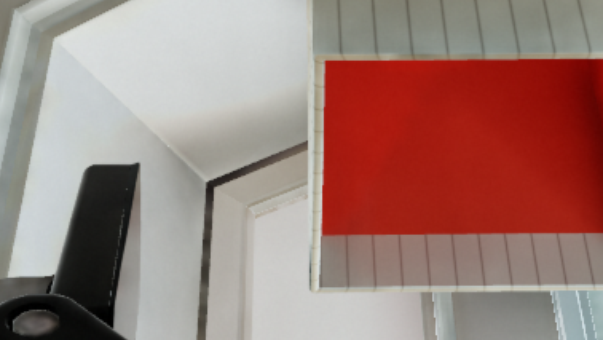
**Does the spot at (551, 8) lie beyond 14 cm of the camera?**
Yes.

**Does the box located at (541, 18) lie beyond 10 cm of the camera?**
Yes.

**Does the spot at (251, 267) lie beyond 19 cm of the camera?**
Yes.

